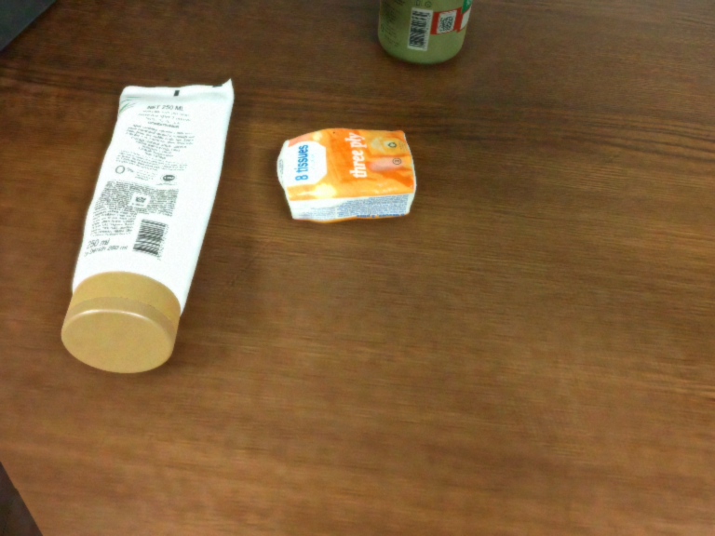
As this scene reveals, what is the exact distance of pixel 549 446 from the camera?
0.915ft

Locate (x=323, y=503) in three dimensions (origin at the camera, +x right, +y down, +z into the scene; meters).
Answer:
(-0.015, 0.101, 0.259)

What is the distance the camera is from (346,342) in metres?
0.306

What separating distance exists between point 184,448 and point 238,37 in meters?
0.315

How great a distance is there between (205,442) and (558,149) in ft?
0.930

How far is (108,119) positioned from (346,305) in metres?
0.211

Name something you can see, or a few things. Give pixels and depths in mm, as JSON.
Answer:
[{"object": "orange tissue pack", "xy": [379, 183], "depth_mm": 335}]

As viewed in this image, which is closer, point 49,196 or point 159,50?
point 49,196

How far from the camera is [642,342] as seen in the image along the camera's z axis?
1.029 ft

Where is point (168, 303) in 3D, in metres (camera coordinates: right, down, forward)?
(-0.084, 0.016, 0.268)

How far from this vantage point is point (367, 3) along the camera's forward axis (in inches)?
19.37

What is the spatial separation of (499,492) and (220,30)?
1.245ft

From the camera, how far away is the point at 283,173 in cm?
34.0

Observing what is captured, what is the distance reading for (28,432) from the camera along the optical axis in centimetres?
27.2

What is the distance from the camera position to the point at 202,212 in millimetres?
317

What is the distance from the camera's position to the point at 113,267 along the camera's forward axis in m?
0.263

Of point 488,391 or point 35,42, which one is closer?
point 488,391
